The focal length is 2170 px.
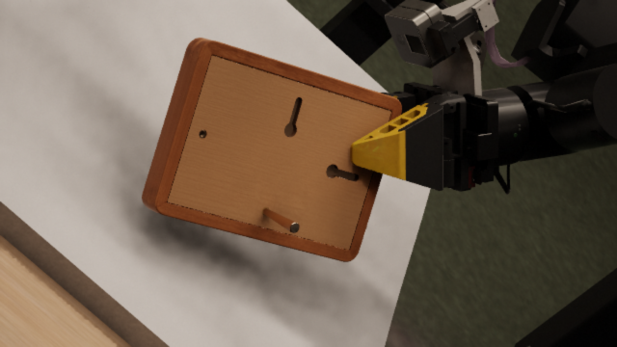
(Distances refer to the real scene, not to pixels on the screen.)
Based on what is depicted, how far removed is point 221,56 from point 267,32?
334 mm

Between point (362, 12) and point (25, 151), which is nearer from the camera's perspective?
point (25, 151)

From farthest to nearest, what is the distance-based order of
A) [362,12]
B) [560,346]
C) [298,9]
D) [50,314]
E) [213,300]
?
1. [298,9]
2. [560,346]
3. [362,12]
4. [213,300]
5. [50,314]

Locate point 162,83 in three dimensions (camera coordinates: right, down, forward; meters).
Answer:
(-0.109, -0.067, 1.619)

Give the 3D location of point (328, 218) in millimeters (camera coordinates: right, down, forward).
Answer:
(14, 31, 1525)

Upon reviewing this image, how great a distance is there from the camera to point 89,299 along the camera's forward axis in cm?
141.4

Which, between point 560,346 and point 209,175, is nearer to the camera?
point 209,175

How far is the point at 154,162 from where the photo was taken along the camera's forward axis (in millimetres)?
1458

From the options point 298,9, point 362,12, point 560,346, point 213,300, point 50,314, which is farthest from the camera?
point 298,9

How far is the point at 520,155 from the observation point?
5.222 feet

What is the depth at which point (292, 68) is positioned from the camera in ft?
4.87

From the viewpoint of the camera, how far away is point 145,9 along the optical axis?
1668mm

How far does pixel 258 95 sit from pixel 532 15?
10.86 inches

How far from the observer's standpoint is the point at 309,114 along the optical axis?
1.50 metres

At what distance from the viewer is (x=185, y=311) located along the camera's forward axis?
145.9 cm

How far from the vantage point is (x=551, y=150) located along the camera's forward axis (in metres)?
1.61

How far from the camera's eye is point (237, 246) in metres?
1.55

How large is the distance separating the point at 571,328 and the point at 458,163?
138.7cm

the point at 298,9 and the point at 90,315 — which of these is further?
the point at 298,9

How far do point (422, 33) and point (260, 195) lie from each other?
16.8 centimetres

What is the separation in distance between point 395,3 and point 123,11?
1.265 ft

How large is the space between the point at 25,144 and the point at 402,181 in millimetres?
433

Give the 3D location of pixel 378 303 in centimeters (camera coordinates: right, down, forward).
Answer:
(5.3, 9.8, 164.3)
